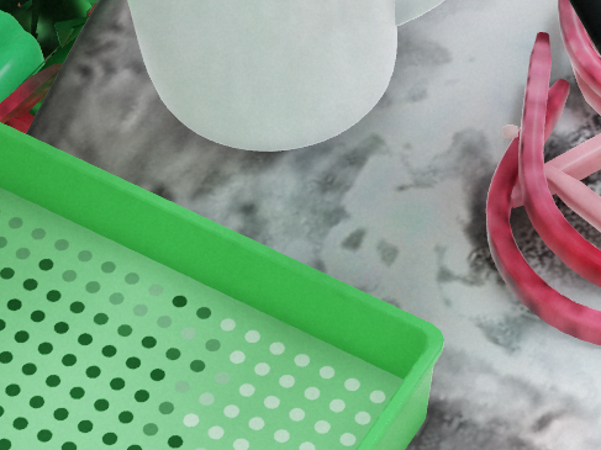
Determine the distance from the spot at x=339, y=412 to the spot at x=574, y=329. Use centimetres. about 6.4 centimetres
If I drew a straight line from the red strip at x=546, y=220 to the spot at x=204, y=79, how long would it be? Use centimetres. about 9.4 centimetres
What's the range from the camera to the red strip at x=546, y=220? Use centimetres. about 68.8 centimetres
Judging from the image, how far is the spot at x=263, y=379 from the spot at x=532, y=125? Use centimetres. about 9.8 centimetres
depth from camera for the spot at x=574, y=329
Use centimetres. about 67.8 centimetres
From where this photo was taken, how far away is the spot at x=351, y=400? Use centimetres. about 66.3 centimetres
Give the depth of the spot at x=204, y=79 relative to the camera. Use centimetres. about 70.1 centimetres
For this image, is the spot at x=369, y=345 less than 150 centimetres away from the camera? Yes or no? yes
